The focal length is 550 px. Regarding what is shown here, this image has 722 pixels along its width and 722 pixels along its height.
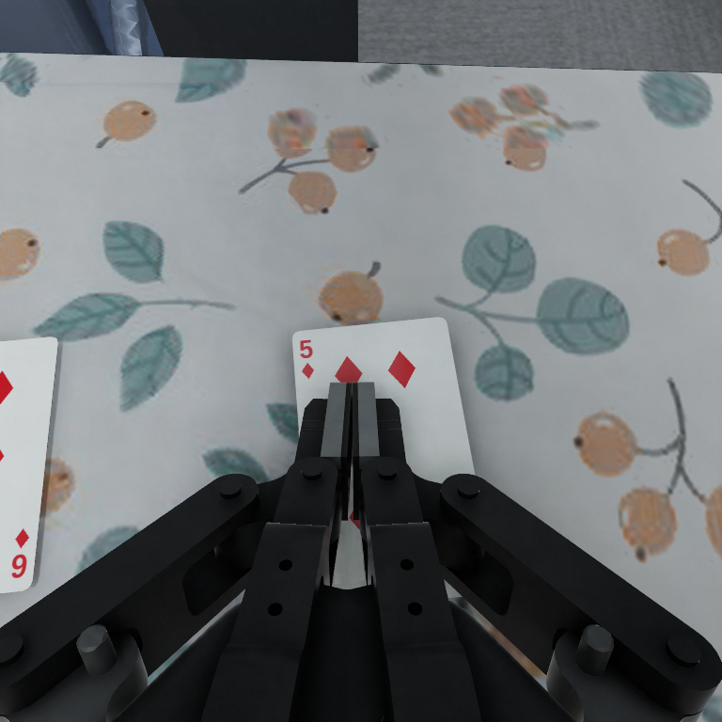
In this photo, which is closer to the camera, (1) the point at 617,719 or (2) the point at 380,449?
(1) the point at 617,719

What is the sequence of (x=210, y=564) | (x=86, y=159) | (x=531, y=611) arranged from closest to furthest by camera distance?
(x=531, y=611), (x=210, y=564), (x=86, y=159)

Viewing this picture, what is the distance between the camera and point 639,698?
0.092 metres

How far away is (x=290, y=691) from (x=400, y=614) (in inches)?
0.86

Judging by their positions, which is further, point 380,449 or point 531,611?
point 380,449

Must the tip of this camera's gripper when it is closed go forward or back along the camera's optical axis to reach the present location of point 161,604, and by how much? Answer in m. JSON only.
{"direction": "back", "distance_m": 0.059}

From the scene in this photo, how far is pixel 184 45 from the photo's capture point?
1.267 feet

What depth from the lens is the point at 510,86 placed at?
0.251 metres

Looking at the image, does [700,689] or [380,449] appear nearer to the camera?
[700,689]

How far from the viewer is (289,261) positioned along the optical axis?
0.712 feet

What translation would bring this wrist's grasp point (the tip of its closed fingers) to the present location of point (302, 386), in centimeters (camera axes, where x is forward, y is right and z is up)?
(2.6, -1.8, 0.9)

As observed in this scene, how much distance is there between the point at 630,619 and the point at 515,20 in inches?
61.29

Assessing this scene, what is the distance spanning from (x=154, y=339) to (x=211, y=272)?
0.113 ft

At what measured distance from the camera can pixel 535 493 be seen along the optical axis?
184 millimetres

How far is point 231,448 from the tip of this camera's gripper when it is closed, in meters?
0.050

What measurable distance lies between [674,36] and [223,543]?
1.650m

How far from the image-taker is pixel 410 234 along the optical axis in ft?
0.727

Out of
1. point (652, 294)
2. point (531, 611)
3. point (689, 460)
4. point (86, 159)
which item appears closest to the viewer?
point (531, 611)

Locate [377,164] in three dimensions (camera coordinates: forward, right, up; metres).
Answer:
(0.235, 0.007, 0.085)

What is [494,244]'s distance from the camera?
0.220 metres

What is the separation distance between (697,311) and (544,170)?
0.084m

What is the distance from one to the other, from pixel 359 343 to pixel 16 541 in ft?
0.425

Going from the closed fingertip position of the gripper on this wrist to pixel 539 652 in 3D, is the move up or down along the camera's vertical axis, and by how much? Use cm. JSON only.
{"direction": "down", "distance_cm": 4.1}

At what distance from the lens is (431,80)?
9.94 inches

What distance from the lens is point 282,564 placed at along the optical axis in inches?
3.98

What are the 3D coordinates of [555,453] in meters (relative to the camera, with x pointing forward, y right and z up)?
(0.189, 0.067, -0.032)

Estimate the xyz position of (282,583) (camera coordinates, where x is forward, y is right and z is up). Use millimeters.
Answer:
(96, -14, -39)
